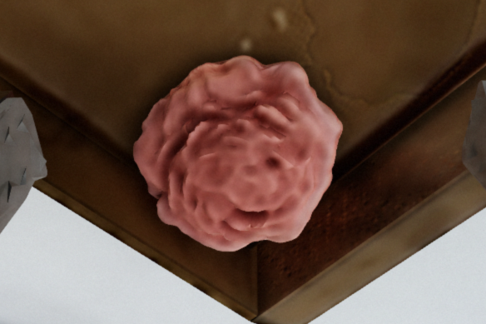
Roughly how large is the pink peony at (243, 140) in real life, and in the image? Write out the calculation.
True size ≈ 5.5 cm
Edge pixels: (188, 235), (290, 61)
Size in pixels = √((290 − 188)² + (235 − 61)²) = 202 px
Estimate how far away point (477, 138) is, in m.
0.069
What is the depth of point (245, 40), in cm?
11.4
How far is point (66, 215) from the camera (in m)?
0.185
